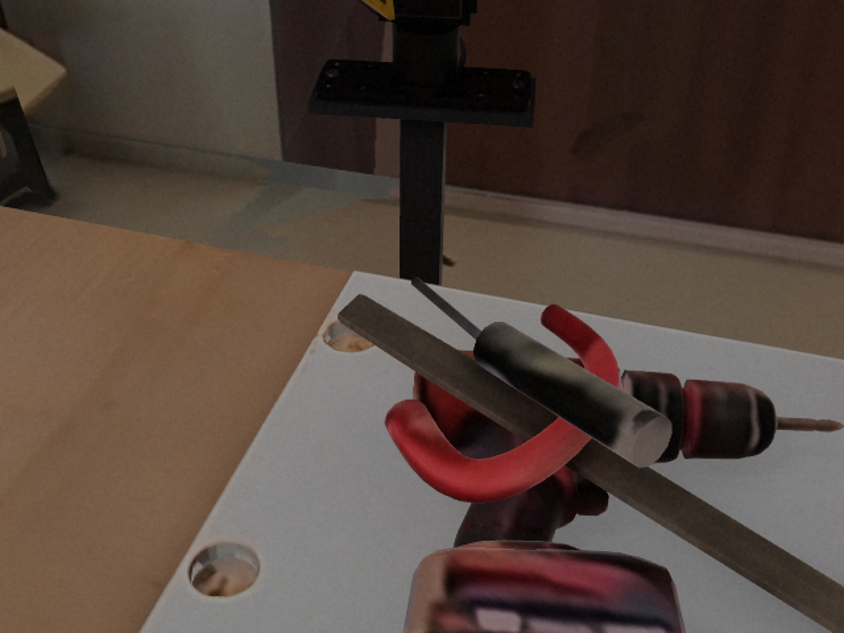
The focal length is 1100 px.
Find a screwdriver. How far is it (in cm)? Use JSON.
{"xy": [496, 346], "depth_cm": 56.7}
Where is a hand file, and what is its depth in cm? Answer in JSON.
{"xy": [661, 508], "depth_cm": 55.1}
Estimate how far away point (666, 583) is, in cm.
46.0
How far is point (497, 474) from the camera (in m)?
0.528
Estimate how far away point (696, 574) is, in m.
0.571
